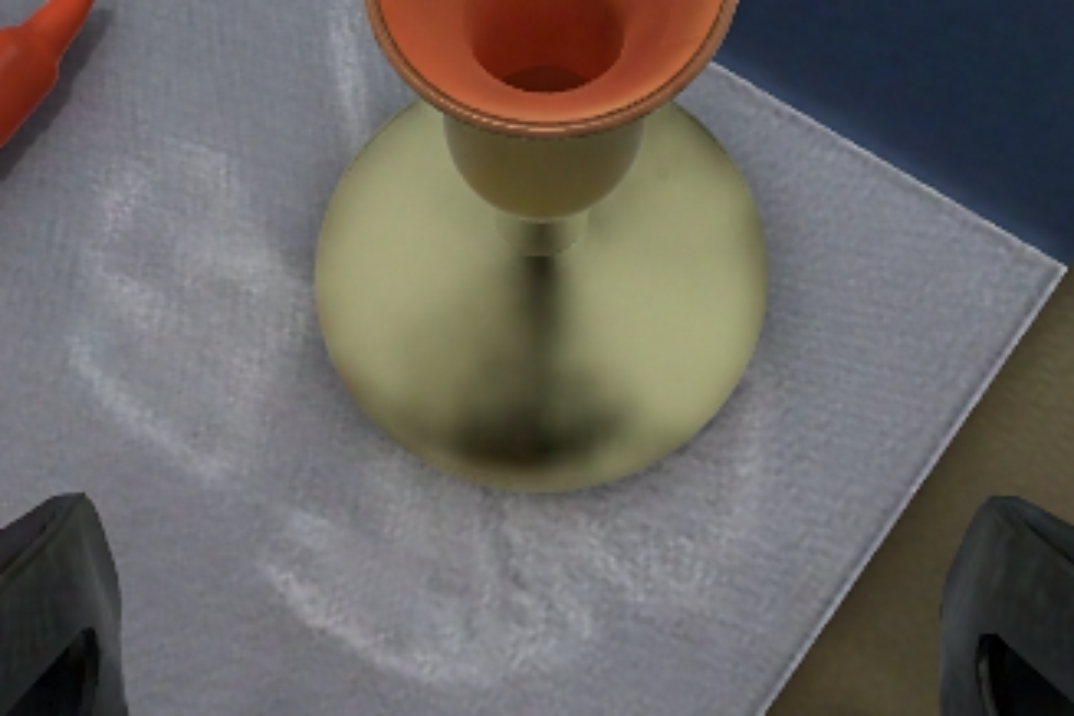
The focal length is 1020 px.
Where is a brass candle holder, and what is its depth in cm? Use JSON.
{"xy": [586, 205], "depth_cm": 11.6}
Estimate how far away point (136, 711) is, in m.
0.152
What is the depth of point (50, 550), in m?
0.080
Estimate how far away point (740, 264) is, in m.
0.152
